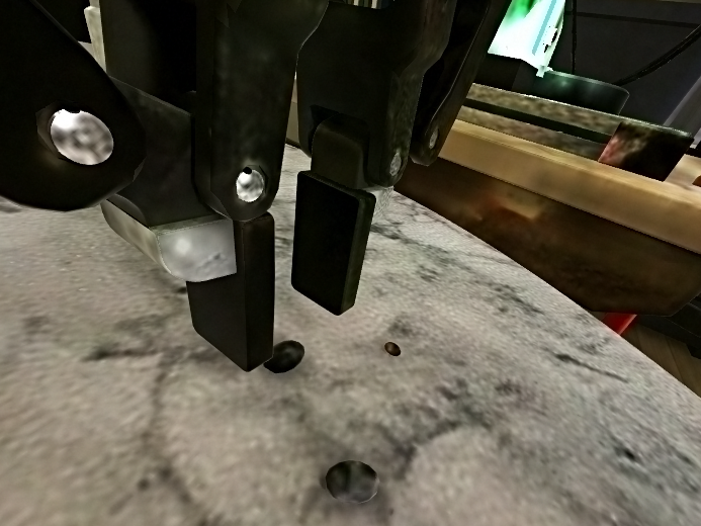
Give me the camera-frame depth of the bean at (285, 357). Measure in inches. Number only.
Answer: 3.8
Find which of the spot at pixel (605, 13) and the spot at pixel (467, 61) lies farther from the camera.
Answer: spot at pixel (605, 13)
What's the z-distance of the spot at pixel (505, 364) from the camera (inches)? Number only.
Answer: 4.5
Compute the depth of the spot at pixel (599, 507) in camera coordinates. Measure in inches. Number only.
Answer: 2.8
